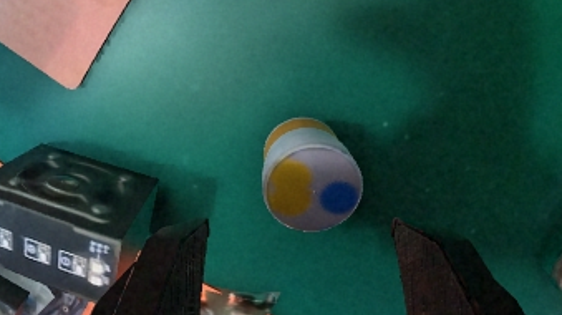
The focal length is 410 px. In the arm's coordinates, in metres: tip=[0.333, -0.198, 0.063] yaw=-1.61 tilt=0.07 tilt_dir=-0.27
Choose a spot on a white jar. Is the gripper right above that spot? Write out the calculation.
White jar: pixel (297, 176)
Spot straight below the gripper: (300, 174)
Offset right in the image ≈ -0.001 m
Offset up in the image ≈ -0.001 m
Image right, in the arm's axes = (cos(yaw), sin(yaw)) = (cos(-1.61), sin(-1.61)) = (-0.039, -0.999)
Image up, in the arm's axes = (-sin(yaw), cos(yaw)) = (0.999, -0.039)
Move = offset right × image right + offset up × image up = -0.001 × (-0.039, -0.999) + (-0.001) × (0.999, -0.039) = (-0.001, 0.001) m
New position = tip + move = (0.333, -0.198) + (-0.001, 0.001) = (0.332, -0.197) m
Distance to move = √((-0.001)² + 0.001²) = 0.001 m
Lined up (within 0.02 m)? 0.001 < 0.02, so yes
